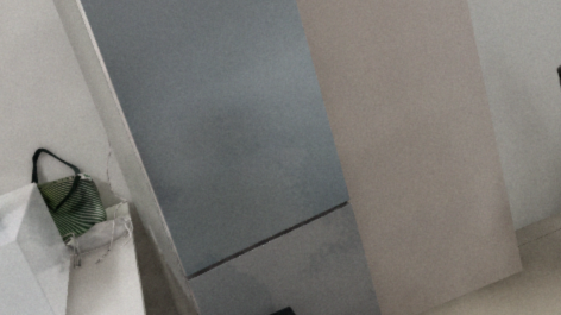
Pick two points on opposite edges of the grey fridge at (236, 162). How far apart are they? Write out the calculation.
Physical size ≈ 62.3 cm
Edges: (133, 199), (331, 130)
Size in the image = √((331 - 133)² + (199 - 130)²) = 210 px
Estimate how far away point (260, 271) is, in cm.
156.2
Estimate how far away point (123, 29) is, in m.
1.318
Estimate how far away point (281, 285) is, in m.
1.591
